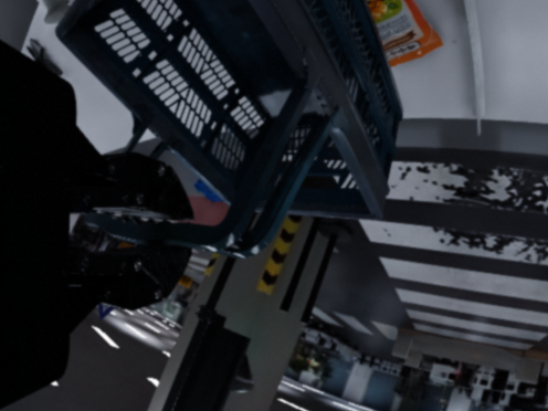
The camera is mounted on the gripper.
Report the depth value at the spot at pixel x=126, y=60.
25.1 in
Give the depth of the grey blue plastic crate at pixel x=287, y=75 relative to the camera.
14.8 in
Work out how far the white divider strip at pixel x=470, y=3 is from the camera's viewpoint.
11.0 in
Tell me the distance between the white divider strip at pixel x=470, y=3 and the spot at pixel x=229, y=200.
15.5 in
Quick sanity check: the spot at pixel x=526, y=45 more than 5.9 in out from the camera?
yes
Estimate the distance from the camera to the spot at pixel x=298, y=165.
7.0 in
